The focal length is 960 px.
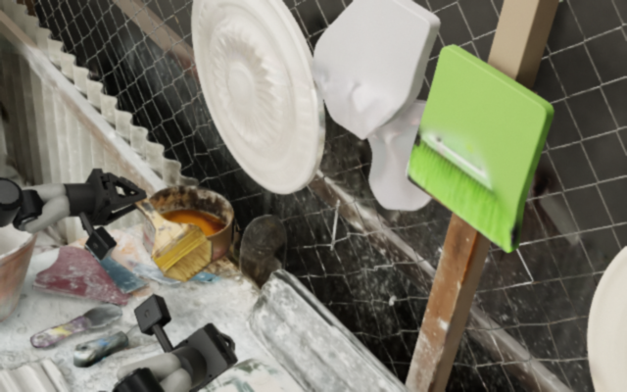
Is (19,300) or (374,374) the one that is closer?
(374,374)

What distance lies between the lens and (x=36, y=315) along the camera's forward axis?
5.779 ft

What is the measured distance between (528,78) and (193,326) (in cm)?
85.6

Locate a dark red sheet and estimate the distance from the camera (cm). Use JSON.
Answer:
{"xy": [86, 283], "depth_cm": 182.9}

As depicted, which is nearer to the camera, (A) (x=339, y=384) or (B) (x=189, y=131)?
(A) (x=339, y=384)

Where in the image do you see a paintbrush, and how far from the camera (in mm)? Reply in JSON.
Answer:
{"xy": [180, 246], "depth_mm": 1665}

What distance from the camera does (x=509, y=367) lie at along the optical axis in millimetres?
1726

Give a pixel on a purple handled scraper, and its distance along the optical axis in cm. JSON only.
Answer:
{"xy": [95, 315], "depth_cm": 176.4}

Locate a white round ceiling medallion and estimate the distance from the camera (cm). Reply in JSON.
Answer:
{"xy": [235, 57], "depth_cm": 168.4}

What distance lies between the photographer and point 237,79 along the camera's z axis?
1.683 meters

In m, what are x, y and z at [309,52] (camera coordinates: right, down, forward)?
(-0.007, -0.232, 1.546)

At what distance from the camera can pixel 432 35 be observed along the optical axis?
1273 mm

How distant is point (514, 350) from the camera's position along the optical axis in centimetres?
170.4

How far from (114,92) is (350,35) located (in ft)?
5.588

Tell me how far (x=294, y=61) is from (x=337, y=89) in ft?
0.409

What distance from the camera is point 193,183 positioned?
2.196 m

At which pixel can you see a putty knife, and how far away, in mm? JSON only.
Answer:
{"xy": [118, 340], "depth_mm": 1702}

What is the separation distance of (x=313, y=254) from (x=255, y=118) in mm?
602

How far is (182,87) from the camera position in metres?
2.574

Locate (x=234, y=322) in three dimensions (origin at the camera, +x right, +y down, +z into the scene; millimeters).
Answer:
(-150, 241, 1815)

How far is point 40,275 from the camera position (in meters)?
1.820

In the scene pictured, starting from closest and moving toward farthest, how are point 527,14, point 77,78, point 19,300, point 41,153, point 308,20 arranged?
point 527,14 → point 19,300 → point 308,20 → point 77,78 → point 41,153
